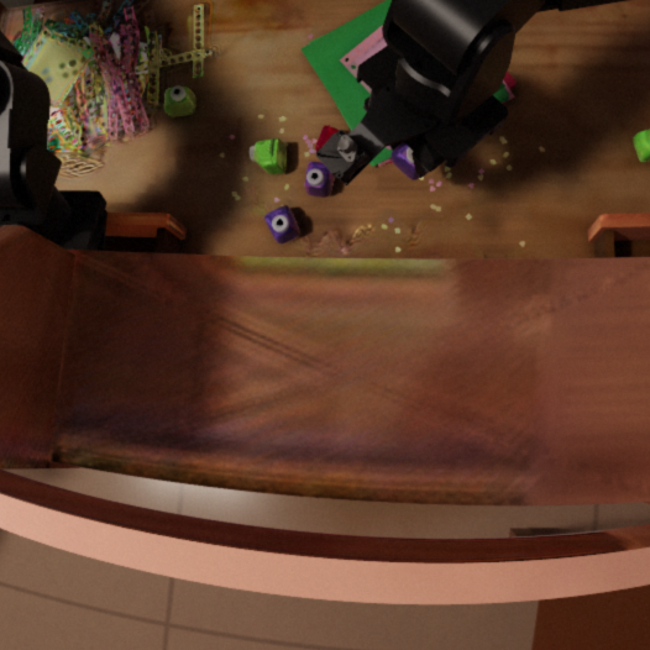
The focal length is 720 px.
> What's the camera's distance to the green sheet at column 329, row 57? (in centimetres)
68.4 centimetres
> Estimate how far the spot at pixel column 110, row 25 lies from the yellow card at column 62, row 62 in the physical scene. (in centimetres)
7.1 centimetres
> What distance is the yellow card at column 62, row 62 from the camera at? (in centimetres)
69.4 centimetres
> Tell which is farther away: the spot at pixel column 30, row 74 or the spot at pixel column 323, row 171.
The spot at pixel column 323, row 171
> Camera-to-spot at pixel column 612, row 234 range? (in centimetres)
58.4 centimetres
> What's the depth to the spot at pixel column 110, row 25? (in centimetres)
71.4 centimetres
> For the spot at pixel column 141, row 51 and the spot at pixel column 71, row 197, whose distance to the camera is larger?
The spot at pixel column 141, row 51
